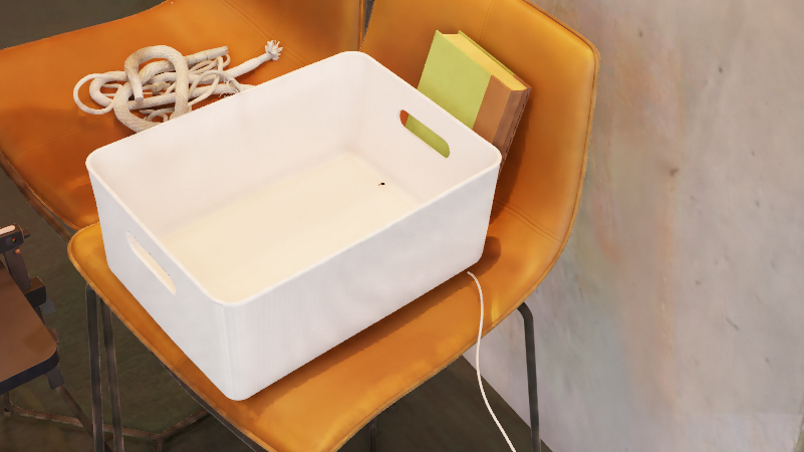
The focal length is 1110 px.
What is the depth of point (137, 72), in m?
1.603
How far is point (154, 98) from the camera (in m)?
1.592
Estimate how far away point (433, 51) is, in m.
1.389
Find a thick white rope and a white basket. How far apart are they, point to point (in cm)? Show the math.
Thick white rope: at (120, 104), depth ≈ 154.9 cm
White basket: at (284, 265), depth ≈ 131.8 cm
Gap across the image ≈ 33.4 cm
Depth gap = 154.9 − 131.8 = 23.1 cm
Total distance = √(gap across the image² + depth gap²) = √(33.4² + 23.1²) = 40.6 cm
